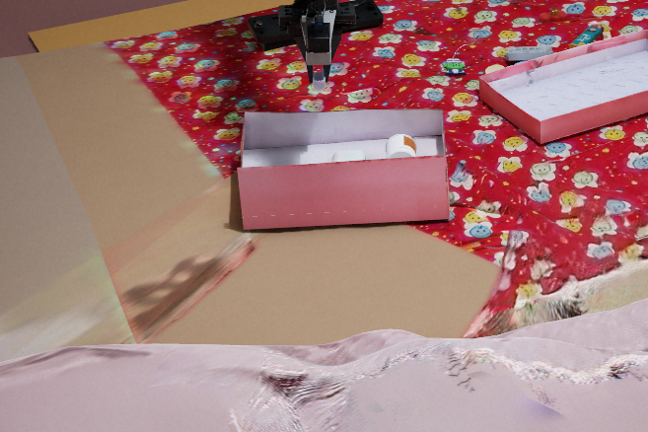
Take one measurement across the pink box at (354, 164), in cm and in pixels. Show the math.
Actual size ≈ 27.4 cm
Edges: (237, 171), (446, 160)
Size in the image = √((446 - 237)² + (171 - 160)²) = 209 px
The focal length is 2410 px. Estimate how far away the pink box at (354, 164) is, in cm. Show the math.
Depth = focal length · actual size / size in the image = 2410 · 27.4 / 209 = 316.0 cm
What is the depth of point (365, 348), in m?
2.788
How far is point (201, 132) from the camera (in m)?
3.425
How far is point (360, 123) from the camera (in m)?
3.310
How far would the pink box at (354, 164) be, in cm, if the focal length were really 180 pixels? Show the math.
Depth = focal length · actual size / size in the image = 180 · 27.4 / 209 = 23.6 cm
